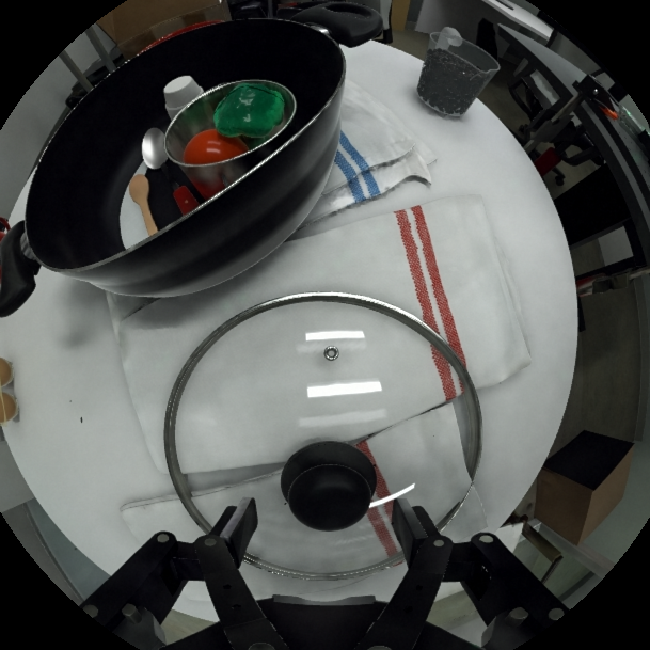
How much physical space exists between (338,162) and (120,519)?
41.8cm

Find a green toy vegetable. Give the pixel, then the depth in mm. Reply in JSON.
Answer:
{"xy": [235, 114], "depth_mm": 121}

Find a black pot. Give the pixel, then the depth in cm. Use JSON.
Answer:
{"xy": [220, 248], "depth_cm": 11.4}

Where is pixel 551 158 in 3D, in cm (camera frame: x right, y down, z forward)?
(33.7, -24.7, 22.4)

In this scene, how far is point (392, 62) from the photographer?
0.221m

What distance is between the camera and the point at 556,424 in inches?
7.19

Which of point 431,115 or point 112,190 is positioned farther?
point 431,115

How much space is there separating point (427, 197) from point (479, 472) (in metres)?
0.249

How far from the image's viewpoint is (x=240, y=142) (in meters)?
0.148

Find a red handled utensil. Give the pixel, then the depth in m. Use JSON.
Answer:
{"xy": [156, 156], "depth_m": 0.185}

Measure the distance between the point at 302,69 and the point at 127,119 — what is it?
0.184 metres

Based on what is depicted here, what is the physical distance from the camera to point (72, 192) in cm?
13.1

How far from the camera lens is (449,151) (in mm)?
205

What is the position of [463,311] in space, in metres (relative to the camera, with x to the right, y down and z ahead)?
(0.107, -0.010, 0.181)

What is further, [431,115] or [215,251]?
[431,115]

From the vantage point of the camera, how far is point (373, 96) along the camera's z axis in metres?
0.211

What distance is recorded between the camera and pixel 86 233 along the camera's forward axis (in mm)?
152

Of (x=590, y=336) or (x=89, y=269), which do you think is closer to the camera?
(x=89, y=269)

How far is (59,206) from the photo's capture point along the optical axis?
0.116 m

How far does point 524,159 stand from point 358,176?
0.239 m
